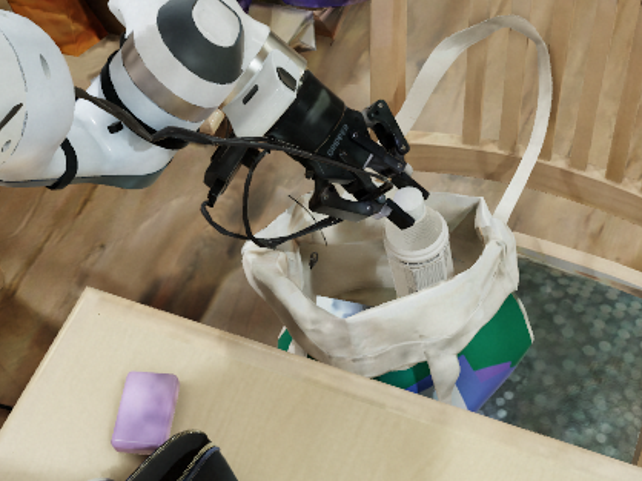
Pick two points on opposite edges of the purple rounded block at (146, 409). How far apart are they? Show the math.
Real size ≈ 7.9 cm
Edge pixels: (137, 453), (154, 372)
Size in pixels = √((154 − 137)² + (453 − 372)²) = 83 px
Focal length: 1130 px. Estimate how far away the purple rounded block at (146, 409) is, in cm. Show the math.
Distance from the camera = focal length × real size / size in pixels = 1130 × 7.9 / 83 = 107.6 cm
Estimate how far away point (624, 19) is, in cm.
222.6
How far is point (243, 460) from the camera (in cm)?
101.3
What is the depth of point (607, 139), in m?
2.08
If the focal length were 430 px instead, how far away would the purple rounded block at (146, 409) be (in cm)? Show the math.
Distance from the camera = focal length × real size / size in pixels = 430 × 7.9 / 83 = 40.9 cm
